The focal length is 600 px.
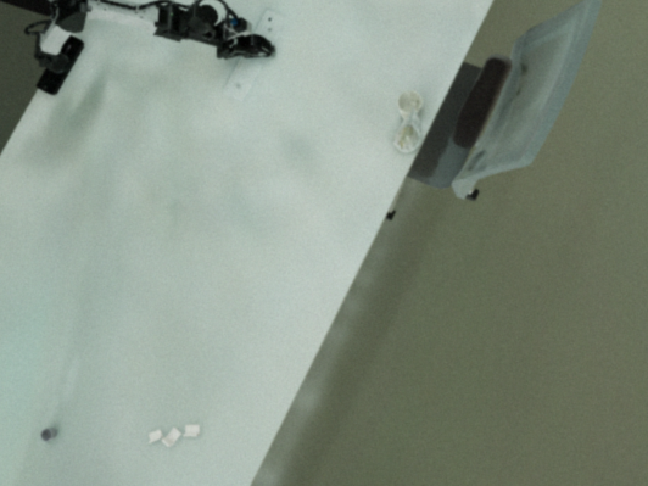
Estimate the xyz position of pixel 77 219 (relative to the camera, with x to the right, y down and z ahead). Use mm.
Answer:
(-751, -70, 1790)

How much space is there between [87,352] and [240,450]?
0.532m

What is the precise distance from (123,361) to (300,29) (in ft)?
3.647

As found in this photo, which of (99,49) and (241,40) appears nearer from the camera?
(241,40)

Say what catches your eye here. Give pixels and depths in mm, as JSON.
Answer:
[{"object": "clear plastic bag", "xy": [406, 132], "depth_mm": 1560}, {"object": "long flat strip", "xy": [247, 68], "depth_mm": 1794}]

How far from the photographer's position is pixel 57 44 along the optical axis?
66.47 inches

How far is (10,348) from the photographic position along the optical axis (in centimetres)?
175.3

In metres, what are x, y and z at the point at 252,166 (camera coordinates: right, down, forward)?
(-0.210, -0.226, 1.745)

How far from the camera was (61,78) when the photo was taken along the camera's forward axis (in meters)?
1.852

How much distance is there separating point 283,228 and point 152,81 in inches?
24.99

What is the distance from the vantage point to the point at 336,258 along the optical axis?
5.485 ft

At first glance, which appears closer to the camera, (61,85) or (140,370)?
(140,370)

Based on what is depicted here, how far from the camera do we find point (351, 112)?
1.733 metres

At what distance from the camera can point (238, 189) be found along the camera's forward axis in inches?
68.50

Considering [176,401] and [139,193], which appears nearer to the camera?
[176,401]

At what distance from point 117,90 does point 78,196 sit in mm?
354

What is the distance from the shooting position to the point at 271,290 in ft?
5.516

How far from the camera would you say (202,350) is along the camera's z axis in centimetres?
167.9
